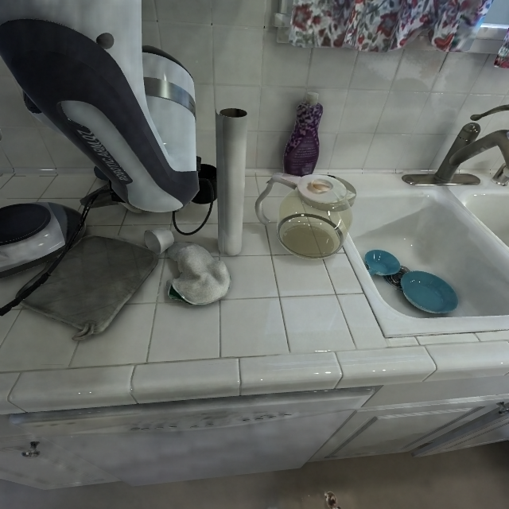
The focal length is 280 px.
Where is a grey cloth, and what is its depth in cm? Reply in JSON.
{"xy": [71, 287], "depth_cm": 50.3}
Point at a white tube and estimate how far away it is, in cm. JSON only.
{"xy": [234, 200], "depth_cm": 50.5}
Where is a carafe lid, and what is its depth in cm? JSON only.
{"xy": [325, 184], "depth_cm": 55.6}
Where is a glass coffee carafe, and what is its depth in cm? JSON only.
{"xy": [324, 223], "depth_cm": 52.6}
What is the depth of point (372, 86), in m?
0.724
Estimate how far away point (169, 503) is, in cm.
99.8
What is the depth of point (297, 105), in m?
0.739
